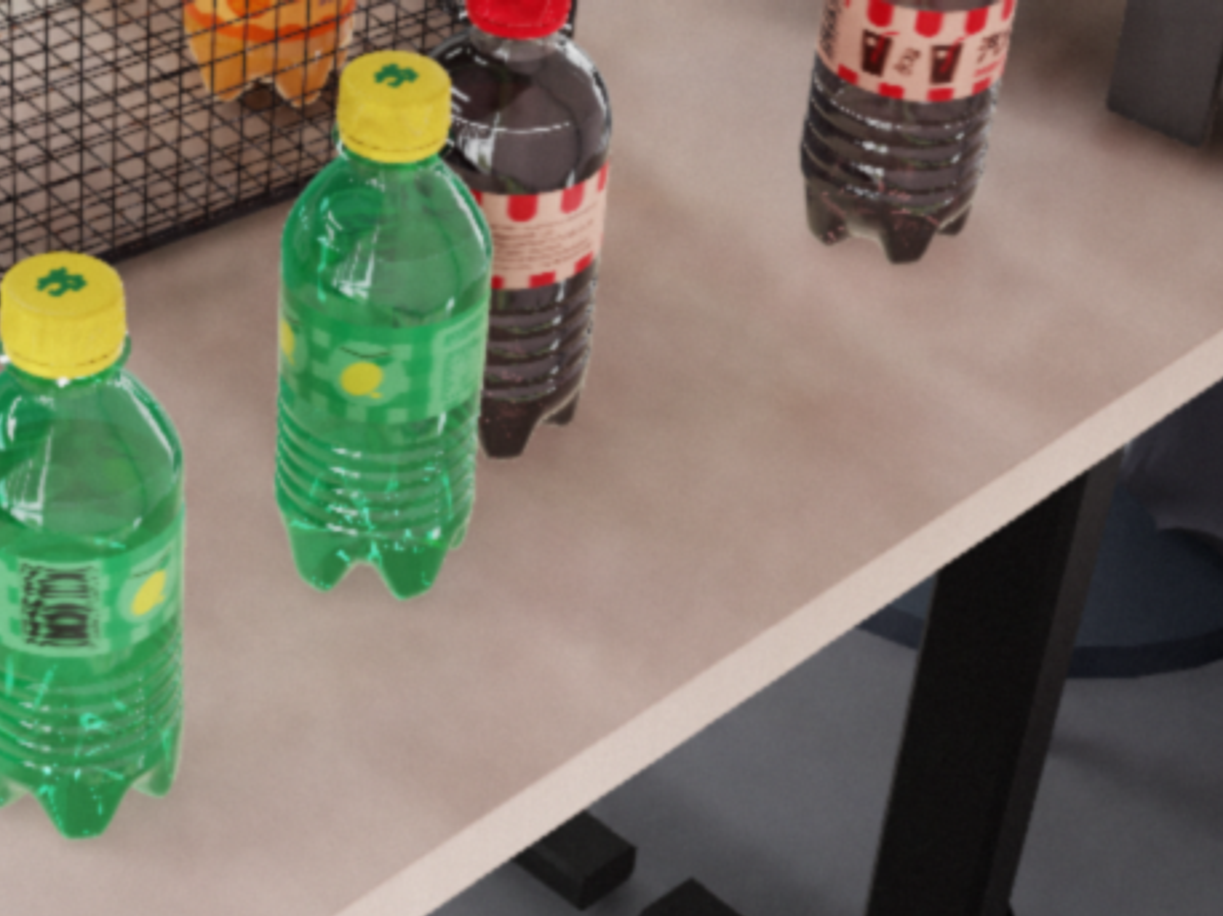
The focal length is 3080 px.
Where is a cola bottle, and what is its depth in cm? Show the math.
Pixel: (930, 60)
Opposite edges: (806, 108), (987, 137)
Apparent span = sqrt((987 - 806)**2 + (137 - 108)**2) = 183 px
Physical span ~ 6.0 cm
Distance = focal length * physical span / apparent span = 3080 * 6.0 / 183 = 101.0 cm
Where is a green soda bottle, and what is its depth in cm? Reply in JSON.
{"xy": [25, 519], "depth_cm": 74.3}
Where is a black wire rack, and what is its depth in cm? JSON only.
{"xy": [209, 220], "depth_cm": 103.5}
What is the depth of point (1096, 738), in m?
2.028
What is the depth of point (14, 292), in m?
0.727
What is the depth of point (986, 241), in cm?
105.7
